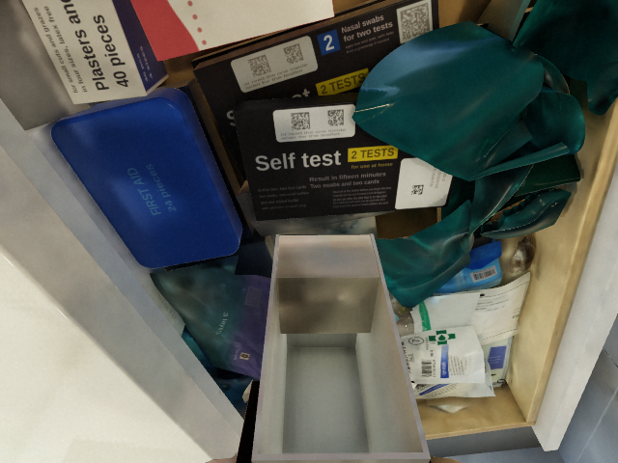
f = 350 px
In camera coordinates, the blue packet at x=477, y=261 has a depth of 39 cm.
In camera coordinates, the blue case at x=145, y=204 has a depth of 31 cm.
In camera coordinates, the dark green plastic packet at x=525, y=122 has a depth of 29 cm.
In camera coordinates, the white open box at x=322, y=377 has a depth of 16 cm.
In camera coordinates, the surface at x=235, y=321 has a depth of 38 cm.
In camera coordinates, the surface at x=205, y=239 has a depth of 33 cm.
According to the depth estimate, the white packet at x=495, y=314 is 44 cm from the camera.
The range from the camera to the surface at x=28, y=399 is 24 cm.
